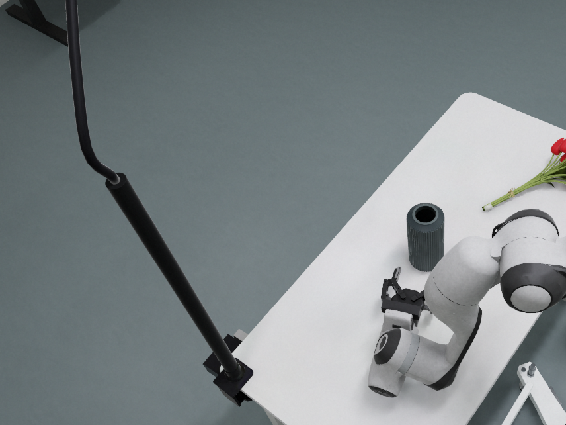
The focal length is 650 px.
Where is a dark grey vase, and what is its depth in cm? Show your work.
Pixel: (432, 218)
Edge pixels: (407, 237), (444, 237)
Size in pixels = 444 − 407 = 37 px
Actual size ≈ 9.4 cm
Depth = focal length × actual size ÷ size in pixels = 650 × 9.4 ÷ 37 = 165.1 cm
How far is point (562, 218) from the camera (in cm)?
180.7
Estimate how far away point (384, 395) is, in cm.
151.4
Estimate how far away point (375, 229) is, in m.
1.86
